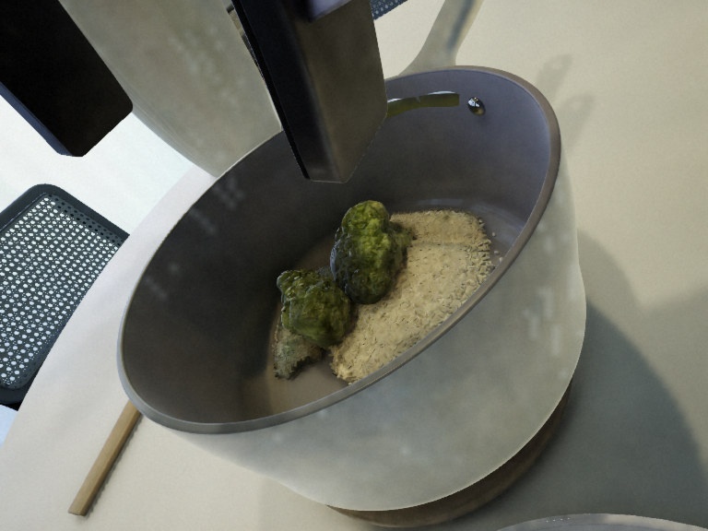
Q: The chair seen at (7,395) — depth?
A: ~76.4 centimeters
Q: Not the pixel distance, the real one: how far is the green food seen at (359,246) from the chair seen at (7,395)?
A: ~87.7 centimeters
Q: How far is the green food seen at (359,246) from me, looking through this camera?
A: ~24.4 centimeters
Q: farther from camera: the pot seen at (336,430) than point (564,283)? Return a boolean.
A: False
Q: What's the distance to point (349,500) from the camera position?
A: ~15.2 centimeters
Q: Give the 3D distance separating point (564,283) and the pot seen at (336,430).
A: ~8.3 centimeters
